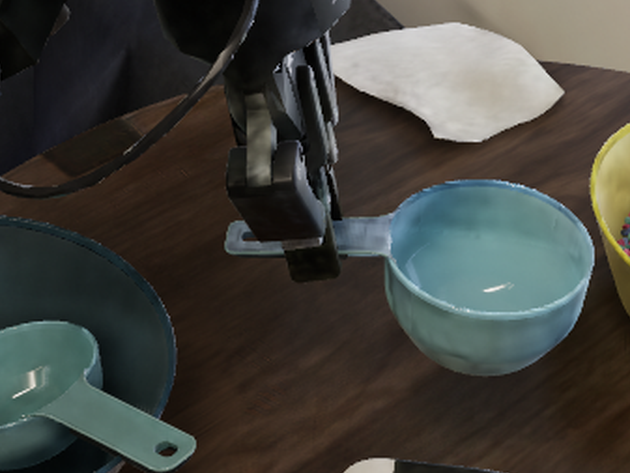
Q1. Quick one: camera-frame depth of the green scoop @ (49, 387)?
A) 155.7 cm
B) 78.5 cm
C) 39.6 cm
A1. B

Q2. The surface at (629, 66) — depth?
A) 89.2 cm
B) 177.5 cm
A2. B

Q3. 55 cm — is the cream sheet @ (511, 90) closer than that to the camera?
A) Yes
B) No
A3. B

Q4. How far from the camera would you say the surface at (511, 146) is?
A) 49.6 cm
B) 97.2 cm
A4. B

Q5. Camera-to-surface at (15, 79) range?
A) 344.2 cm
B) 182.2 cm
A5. B

